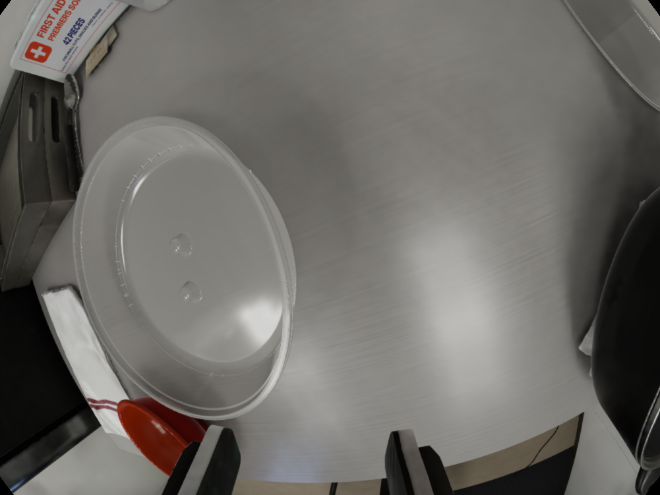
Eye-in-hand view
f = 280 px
1. What's the depth to point (600, 333), in millimetres?
131
2. Which of these two is further from the camera: the sugar packet seen at (101, 52), point (236, 6)?
sugar packet seen at (101, 52)
3. What depth does the camera see the wooden tray seen at (30, 176) at, in millimetres?
203
4. Estimate the distance between the camera and point (162, 443). I need it in millimetres.
296
5. How much more remote from the camera is the metal spoon seen at (71, 100) than point (442, 258), in millimetres?
60
